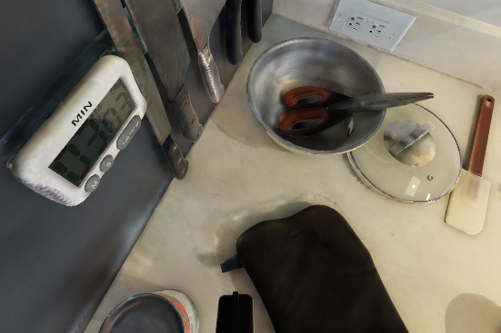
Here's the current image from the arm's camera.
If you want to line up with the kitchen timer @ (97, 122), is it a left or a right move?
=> The side of the gripper that the kitchen timer @ (97, 122) is on is the left.
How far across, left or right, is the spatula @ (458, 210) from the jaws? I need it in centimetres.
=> The lateral shift required before the jaws line up with the spatula @ (458, 210) is 30.2 centimetres right.
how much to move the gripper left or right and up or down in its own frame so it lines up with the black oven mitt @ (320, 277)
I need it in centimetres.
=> The in-plane displacement from the gripper axis to the black oven mitt @ (320, 277) amounts to 8.7 centimetres right and 16.6 centimetres down.
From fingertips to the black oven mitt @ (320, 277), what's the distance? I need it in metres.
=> Straight-line range from the fingertips to the black oven mitt @ (320, 277): 0.264 metres.
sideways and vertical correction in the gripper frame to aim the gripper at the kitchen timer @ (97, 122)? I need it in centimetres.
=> The in-plane displacement from the gripper axis to the kitchen timer @ (97, 122) amounts to 8.3 centimetres left and 5.0 centimetres up.
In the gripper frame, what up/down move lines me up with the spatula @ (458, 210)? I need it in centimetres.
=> In the gripper's frame, the vertical correction needed to align with the spatula @ (458, 210) is 13.9 centimetres down.
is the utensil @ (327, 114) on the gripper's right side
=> yes
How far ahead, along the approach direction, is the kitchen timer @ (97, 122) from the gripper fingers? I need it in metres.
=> In the pointing direction, the distance still to close between the jaws and the kitchen timer @ (97, 122) is 0.080 metres.
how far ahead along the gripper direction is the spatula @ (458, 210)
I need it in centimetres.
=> The gripper's remaining advance to be level with the spatula @ (458, 210) is 27.9 centimetres.
